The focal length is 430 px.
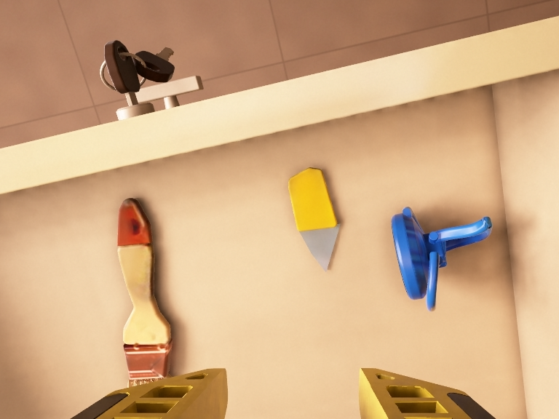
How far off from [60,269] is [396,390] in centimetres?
29.3

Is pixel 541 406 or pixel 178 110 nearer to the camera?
pixel 178 110

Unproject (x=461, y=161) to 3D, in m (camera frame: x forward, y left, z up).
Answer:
(0.285, -0.124, 0.033)

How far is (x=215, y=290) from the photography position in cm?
33.0

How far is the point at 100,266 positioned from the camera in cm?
33.5

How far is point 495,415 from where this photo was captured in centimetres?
33.5

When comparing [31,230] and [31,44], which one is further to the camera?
[31,44]

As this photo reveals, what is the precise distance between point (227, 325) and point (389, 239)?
141 mm

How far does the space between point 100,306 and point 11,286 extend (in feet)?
0.225

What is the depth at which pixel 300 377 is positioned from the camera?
0.343 metres

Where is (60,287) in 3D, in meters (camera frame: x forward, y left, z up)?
(0.343, 0.166, -0.060)

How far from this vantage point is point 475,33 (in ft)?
2.623

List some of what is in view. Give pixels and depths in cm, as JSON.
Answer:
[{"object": "wooden paintbrush", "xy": [151, 348], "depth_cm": 33.5}, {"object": "blue suction cup", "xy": [418, 249], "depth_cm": 25.3}]

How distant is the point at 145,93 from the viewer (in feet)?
0.843

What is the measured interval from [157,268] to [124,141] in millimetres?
164

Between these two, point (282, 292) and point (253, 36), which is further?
point (253, 36)

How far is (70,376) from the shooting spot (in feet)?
1.196

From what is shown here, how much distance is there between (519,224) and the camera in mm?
270
